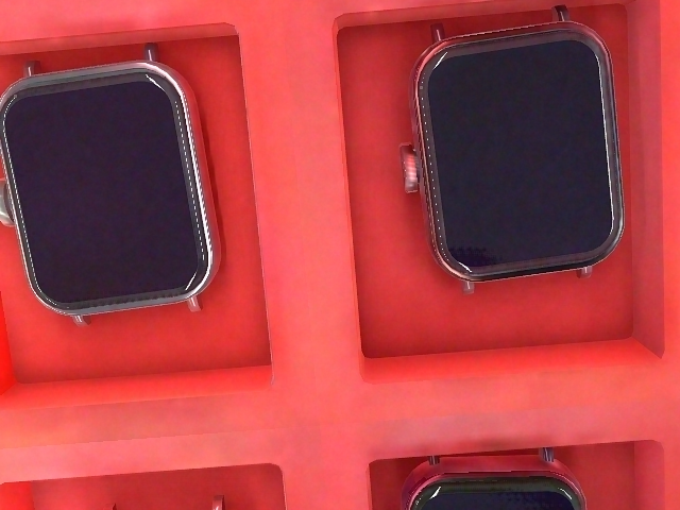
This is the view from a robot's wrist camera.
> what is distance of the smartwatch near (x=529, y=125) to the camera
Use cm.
13.6 cm
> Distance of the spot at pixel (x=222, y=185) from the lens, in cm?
15.2 cm
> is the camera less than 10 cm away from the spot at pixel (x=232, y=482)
no
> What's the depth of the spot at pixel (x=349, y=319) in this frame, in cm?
14.1 cm
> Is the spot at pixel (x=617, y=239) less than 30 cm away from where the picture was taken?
yes
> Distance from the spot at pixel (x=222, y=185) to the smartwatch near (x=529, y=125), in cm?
5.9 cm
